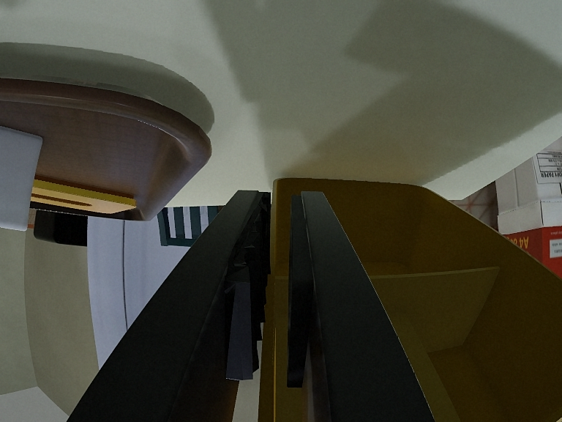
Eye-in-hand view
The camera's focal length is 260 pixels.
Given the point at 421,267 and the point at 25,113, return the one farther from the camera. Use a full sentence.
Of the point at 421,267 and the point at 25,113, the one sitting further away is the point at 421,267.
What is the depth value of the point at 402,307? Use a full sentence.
The camera sees the point at 402,307 at a depth of 4.7 inches.
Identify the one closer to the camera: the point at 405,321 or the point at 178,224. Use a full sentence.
Looking at the point at 405,321 and the point at 178,224, what sits nearer the lens is the point at 405,321.
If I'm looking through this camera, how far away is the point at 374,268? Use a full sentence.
As far as I can tell, the point at 374,268 is 9.2 inches from the camera.
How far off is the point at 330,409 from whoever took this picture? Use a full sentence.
Measured from the camera, the point at 330,409 is 0.7 inches away.
